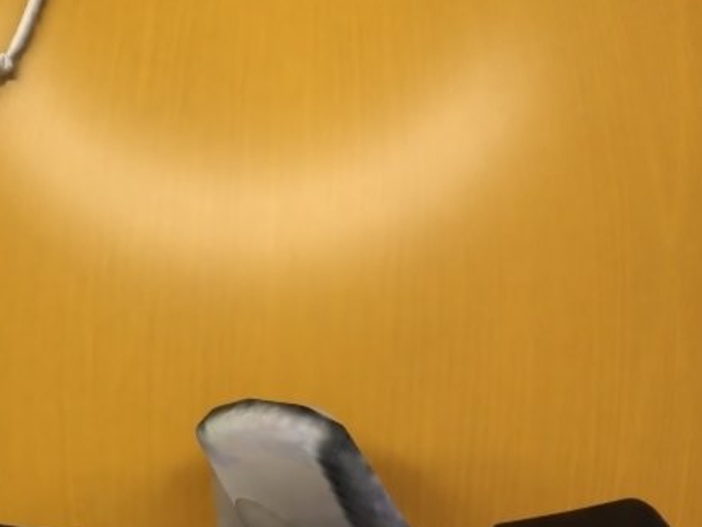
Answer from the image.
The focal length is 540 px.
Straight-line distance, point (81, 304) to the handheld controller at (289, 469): 0.146 meters.
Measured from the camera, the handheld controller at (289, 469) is 0.081 meters away.
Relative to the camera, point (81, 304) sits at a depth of 0.190 meters.
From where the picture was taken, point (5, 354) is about 0.183 meters away.
